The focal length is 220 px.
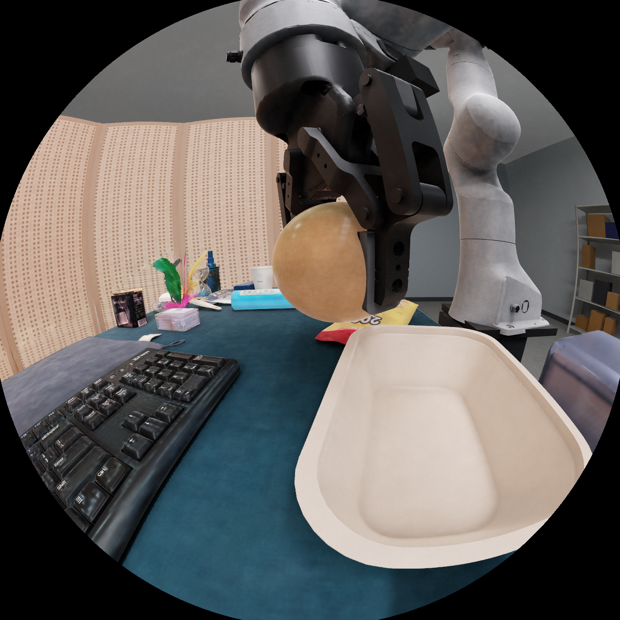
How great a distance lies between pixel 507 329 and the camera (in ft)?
0.767

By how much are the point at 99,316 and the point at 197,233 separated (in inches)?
25.94

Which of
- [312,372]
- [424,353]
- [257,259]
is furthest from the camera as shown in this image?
[257,259]

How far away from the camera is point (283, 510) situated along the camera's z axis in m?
0.077

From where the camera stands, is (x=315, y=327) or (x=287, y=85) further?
(x=315, y=327)

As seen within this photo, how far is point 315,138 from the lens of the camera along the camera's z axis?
0.079 m

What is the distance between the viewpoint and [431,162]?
2.28 inches

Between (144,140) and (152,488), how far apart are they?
137.0 cm

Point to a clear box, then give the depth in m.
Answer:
(168,319), 0.350 m

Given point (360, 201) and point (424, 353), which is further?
point (424, 353)

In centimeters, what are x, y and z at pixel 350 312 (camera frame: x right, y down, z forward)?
(1.9, 0.1, 10.0)

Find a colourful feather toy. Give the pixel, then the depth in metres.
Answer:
(170,273), 0.434 metres

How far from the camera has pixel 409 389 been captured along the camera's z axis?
171 millimetres

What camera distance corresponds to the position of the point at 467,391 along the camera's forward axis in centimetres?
13.9

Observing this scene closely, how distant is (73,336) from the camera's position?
0.553 meters

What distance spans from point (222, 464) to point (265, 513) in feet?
0.147

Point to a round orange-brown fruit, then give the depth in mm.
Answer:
[304,269], 92 mm

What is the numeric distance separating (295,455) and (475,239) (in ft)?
1.228

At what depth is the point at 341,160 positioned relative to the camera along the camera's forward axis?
76 millimetres

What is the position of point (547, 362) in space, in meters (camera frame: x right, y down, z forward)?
(0.316, 0.069, 0.160)

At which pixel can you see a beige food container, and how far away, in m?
(423, 443), 0.110 m
